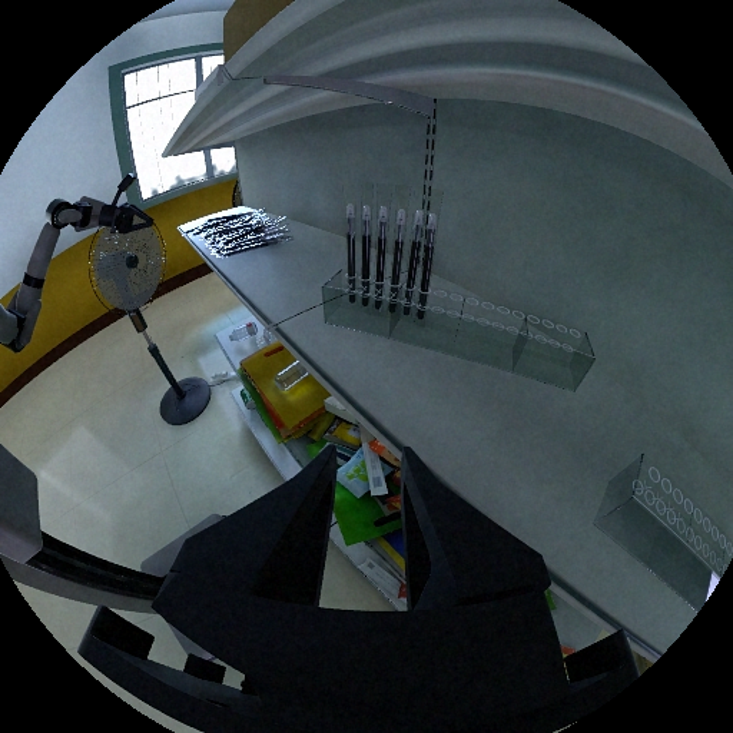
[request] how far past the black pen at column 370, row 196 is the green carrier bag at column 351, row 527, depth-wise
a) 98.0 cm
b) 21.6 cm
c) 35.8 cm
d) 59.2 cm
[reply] c
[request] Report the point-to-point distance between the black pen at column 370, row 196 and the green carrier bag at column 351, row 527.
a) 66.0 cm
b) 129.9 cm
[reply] a
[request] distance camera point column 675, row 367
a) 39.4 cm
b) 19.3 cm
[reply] b
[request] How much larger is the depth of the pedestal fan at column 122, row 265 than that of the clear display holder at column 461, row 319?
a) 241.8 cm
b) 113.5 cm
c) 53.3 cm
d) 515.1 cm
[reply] c
